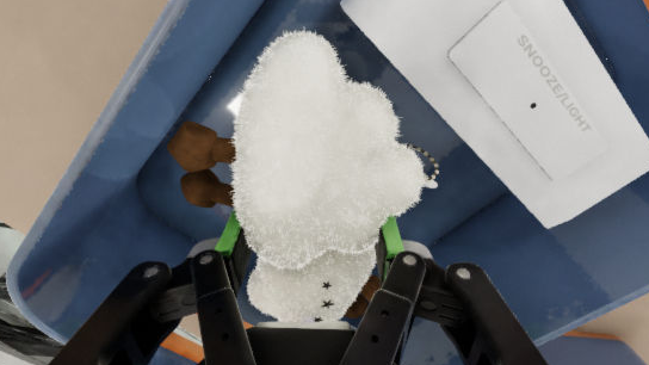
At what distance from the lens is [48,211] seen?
112mm

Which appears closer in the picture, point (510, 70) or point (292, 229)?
point (510, 70)

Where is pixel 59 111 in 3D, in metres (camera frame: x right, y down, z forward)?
(-0.162, -0.044, 0.195)

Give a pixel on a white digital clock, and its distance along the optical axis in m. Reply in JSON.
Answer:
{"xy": [560, 127], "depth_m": 0.108}

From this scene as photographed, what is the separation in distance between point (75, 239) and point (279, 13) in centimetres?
15.2

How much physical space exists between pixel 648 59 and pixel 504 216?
10.3 cm

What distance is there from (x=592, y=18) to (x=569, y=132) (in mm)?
87

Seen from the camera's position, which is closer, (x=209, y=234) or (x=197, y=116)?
(x=197, y=116)

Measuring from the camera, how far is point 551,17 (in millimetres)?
92

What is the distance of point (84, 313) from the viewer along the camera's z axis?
161 mm

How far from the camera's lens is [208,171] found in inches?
5.76

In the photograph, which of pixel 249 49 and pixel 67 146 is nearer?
pixel 249 49

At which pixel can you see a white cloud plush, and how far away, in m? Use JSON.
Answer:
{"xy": [291, 190], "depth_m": 0.120}

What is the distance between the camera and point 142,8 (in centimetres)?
16.5

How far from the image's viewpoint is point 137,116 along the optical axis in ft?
0.372

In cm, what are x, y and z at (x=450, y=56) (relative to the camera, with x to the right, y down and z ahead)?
(3.9, -3.9, 9.7)

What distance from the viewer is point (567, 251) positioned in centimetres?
16.0

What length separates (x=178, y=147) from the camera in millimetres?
119

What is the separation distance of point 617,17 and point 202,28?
17.6 centimetres
